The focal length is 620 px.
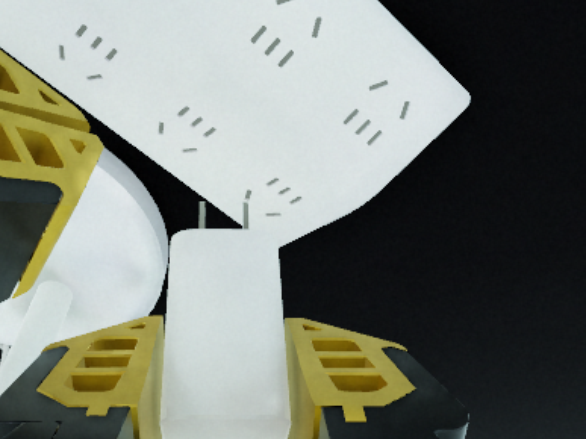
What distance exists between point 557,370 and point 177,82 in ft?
0.911

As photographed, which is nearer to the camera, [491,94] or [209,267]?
[209,267]

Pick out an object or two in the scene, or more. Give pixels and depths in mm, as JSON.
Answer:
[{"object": "white plug adapter", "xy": [206, 311], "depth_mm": 149}]

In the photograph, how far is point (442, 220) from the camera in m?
0.300

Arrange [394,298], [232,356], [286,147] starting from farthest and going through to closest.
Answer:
1. [394,298]
2. [286,147]
3. [232,356]

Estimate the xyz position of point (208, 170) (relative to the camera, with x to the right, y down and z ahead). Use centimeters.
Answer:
(-3.4, -2.0, 24.4)

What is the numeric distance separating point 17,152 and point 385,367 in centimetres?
8.7

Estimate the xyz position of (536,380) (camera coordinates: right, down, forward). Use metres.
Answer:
(0.138, 0.092, 0.375)

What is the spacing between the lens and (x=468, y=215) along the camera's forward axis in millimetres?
298

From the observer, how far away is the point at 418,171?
28.3cm

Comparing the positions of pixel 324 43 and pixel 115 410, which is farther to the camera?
pixel 324 43

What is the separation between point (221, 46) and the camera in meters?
0.203

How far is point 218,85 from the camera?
0.691ft

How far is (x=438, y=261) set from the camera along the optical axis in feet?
1.039

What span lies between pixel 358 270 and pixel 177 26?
168 mm

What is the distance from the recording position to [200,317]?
0.148 metres

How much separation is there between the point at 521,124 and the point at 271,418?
0.184m

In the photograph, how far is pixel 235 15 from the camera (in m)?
0.199
